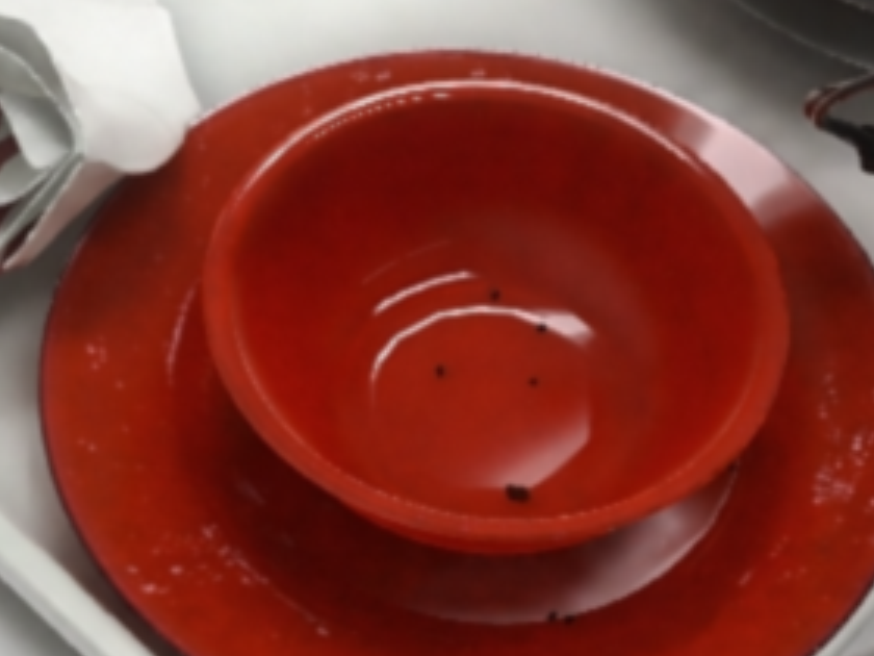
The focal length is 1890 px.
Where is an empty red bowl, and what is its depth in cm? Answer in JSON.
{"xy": [544, 273], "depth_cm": 59.7}
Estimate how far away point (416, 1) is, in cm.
67.7
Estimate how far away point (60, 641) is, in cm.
51.5
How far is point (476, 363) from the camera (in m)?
0.578
